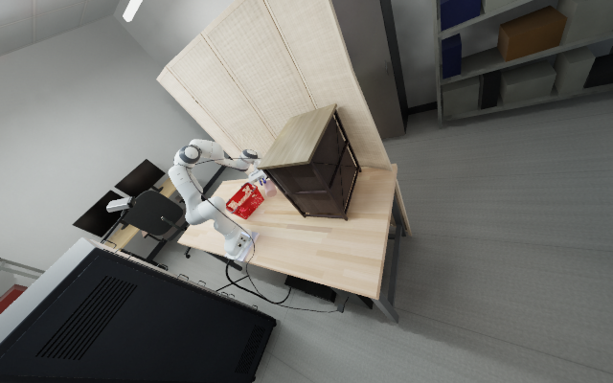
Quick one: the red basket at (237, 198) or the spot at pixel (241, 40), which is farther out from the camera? The red basket at (237, 198)
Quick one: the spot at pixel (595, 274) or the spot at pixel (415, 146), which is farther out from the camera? The spot at pixel (415, 146)
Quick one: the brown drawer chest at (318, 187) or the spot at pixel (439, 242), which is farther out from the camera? The spot at pixel (439, 242)
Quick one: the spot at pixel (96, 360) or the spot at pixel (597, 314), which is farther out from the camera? The spot at pixel (597, 314)
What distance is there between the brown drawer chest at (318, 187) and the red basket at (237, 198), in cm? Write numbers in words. Ninety-one centimetres
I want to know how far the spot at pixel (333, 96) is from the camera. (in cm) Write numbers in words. One hundred centimetres
